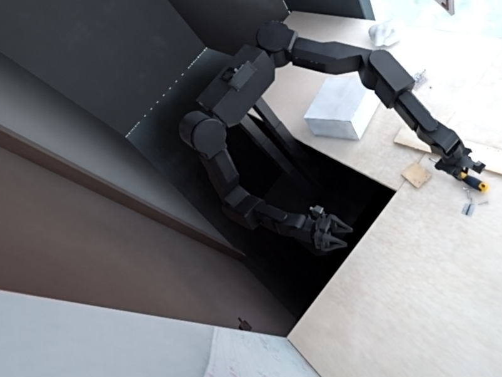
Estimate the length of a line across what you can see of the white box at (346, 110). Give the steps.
Physical size ≈ 25.1 cm
Endpoints: (316, 95), (368, 122)
Size in the image = √((368 − 316)² + (122 − 95)²) = 59 px
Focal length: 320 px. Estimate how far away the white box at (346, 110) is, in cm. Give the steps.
Distance = focal length × physical size ÷ size in the image = 320 × 25.1 ÷ 59 = 136.1 cm
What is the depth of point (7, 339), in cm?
36.3
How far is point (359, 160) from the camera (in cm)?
127.1
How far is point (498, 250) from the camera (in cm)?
91.1
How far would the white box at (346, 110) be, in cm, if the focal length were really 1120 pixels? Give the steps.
Distance = focal length × physical size ÷ size in the image = 1120 × 25.1 ÷ 59 = 476.5 cm
